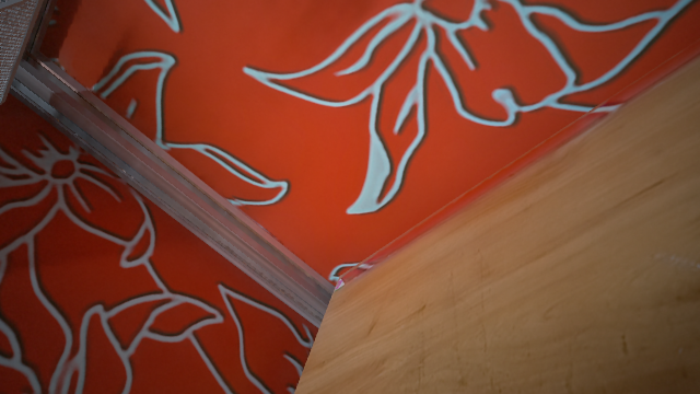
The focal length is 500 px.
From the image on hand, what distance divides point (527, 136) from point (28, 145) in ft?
1.44

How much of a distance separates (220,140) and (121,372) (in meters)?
0.22

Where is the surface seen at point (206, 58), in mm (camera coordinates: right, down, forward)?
(-125, -120, 430)

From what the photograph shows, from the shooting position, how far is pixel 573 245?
0.28m

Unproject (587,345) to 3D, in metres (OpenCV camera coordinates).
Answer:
(0.107, 0.067, 0.223)

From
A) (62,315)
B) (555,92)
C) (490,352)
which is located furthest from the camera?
(62,315)

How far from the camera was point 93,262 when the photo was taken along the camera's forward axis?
1.427ft

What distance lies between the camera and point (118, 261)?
0.45 m

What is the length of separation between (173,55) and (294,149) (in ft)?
0.44

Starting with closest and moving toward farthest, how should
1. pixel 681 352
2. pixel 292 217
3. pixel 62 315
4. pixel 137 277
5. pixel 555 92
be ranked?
pixel 681 352 < pixel 555 92 < pixel 62 315 < pixel 137 277 < pixel 292 217

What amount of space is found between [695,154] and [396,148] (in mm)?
226

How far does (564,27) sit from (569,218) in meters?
0.14

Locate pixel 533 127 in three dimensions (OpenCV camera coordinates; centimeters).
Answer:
(14.3, -5.4, 38.6)

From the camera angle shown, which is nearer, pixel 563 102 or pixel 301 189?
pixel 563 102

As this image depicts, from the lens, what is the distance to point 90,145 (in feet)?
1.59

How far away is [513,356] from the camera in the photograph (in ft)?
0.84

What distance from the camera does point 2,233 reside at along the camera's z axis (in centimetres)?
40.0

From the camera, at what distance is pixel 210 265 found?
1.681 ft

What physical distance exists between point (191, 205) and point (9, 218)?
0.493 feet

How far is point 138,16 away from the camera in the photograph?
1.382 feet

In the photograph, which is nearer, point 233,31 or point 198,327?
point 233,31

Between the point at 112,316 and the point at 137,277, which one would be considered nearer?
the point at 112,316

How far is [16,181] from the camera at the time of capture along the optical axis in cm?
42.8
